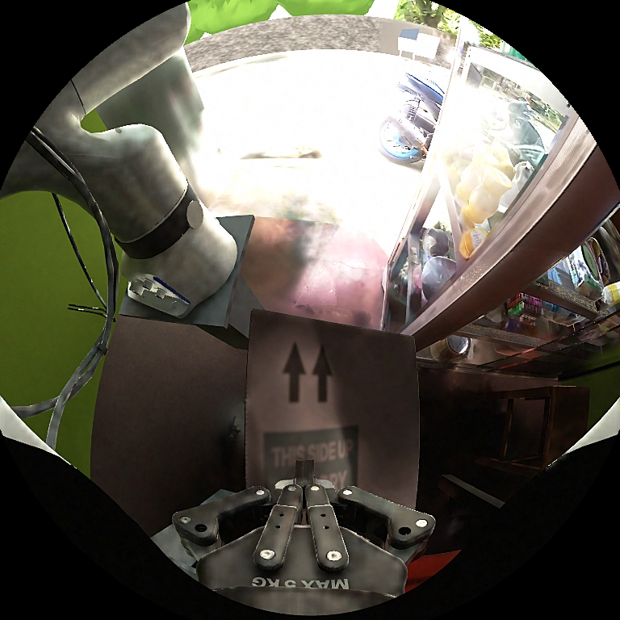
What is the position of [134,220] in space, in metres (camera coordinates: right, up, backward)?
(-0.171, 0.087, -0.165)

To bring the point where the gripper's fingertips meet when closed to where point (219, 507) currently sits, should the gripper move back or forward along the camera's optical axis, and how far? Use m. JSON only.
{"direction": "back", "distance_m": 0.068}

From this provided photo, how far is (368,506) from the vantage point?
0.277ft

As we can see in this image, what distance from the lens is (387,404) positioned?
0.212 m

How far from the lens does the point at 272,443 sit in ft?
0.489

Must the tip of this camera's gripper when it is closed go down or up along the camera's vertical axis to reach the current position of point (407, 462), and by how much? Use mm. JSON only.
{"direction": "down", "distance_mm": 47}

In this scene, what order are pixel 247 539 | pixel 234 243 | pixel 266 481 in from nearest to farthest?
pixel 247 539 → pixel 266 481 → pixel 234 243

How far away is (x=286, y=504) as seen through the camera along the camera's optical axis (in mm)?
89

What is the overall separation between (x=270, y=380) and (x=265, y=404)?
0.061 feet

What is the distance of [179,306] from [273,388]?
22.0 centimetres

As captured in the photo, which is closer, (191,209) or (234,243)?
(191,209)

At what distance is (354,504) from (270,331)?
0.447 feet

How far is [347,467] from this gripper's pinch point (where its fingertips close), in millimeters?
46

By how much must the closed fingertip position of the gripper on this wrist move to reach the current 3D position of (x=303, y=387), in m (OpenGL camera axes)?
(-0.002, 0.062, -0.029)

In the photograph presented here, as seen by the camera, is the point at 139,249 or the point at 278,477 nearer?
the point at 278,477

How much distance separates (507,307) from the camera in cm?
41.4

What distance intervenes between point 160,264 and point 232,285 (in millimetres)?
110

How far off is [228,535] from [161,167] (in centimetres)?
28.6

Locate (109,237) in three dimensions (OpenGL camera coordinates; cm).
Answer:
(-13.6, 4.9, -10.7)

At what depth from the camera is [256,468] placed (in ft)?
0.447

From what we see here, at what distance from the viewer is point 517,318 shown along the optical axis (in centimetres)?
39.4

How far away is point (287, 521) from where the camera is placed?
7.2 centimetres

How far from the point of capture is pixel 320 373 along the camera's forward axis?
0.616 ft

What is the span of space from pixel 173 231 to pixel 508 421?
3.031 ft

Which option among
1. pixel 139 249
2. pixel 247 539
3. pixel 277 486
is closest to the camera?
pixel 247 539

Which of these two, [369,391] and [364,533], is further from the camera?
[369,391]

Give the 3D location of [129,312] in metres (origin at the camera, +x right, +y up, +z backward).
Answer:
(-0.315, -0.005, -0.313)
